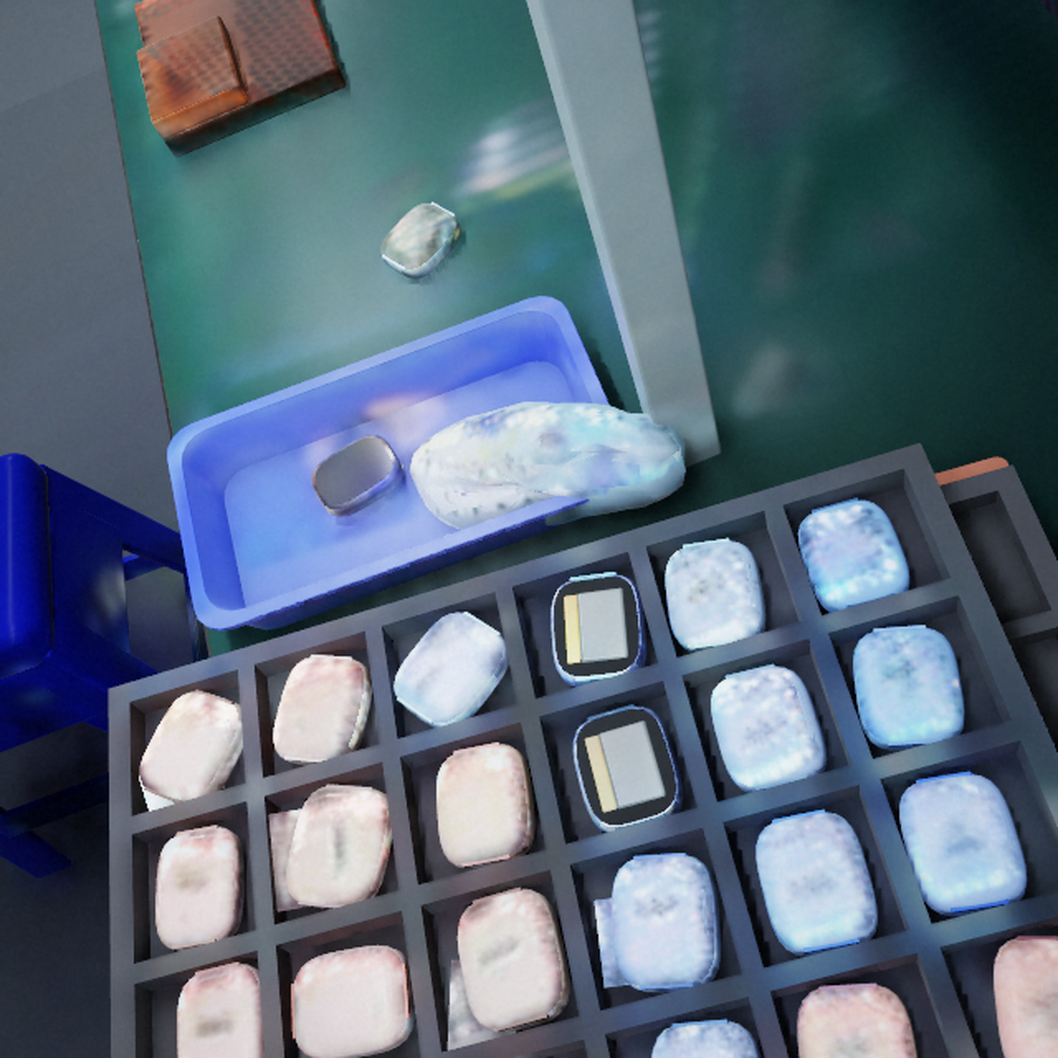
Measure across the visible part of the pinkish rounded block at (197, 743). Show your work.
True size ~ 5.5 cm
Edge pixels: (169, 800), (221, 697)
Size in the image = sqrt((221 - 169)**2 + (800 - 697)**2) = 115 px
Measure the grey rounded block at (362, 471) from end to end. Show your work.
True size ~ 5.6 cm
Edge pixels: (319, 499), (395, 451)
Size in the image = sqrt((395 - 319)**2 + (499 - 451)**2) = 90 px
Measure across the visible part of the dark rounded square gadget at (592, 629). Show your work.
True size ~ 4.5 cm
Edge pixels: (552, 635), (644, 622)
Size in the image = sqrt((644 - 552)**2 + (635 - 622)**2) = 93 px
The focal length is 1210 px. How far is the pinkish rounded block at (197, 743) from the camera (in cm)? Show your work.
Distance = focal length * true size / size in the image = 1210 * 5.5 / 115 = 57.9 cm
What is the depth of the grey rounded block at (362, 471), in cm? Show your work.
Distance = focal length * true size / size in the image = 1210 * 5.6 / 90 = 75.3 cm
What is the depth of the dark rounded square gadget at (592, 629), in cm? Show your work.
Distance = focal length * true size / size in the image = 1210 * 4.5 / 93 = 58.5 cm
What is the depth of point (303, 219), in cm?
91.3
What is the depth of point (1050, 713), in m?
0.575
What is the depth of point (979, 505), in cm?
63.2
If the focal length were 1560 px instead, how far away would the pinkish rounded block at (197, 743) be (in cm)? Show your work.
Distance = focal length * true size / size in the image = 1560 * 5.5 / 115 = 74.6 cm
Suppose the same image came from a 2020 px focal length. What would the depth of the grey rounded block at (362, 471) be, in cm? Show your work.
Distance = focal length * true size / size in the image = 2020 * 5.6 / 90 = 125.7 cm
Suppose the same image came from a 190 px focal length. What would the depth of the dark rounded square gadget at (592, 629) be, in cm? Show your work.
Distance = focal length * true size / size in the image = 190 * 4.5 / 93 = 9.2 cm
